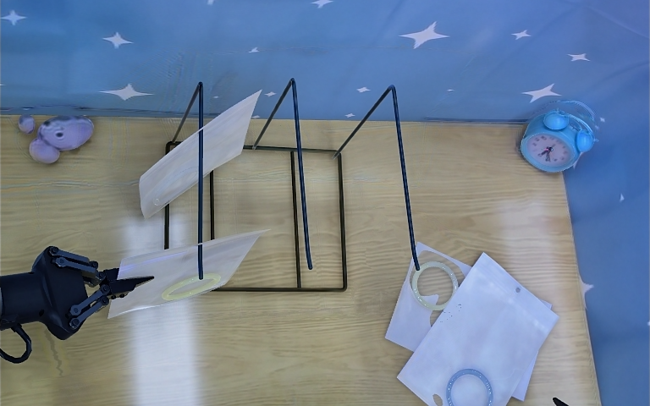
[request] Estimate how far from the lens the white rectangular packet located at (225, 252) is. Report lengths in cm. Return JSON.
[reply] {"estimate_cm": 84.9}
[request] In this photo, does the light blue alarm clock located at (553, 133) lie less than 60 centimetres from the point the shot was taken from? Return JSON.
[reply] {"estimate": false}
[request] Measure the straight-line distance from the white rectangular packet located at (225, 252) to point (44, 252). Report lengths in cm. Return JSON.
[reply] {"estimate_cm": 19.5}
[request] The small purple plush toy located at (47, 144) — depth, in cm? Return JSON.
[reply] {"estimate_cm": 100.3}
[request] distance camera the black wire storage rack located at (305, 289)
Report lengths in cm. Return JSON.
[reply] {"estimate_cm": 107.0}
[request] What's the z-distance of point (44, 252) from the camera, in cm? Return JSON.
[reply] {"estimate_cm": 75.1}
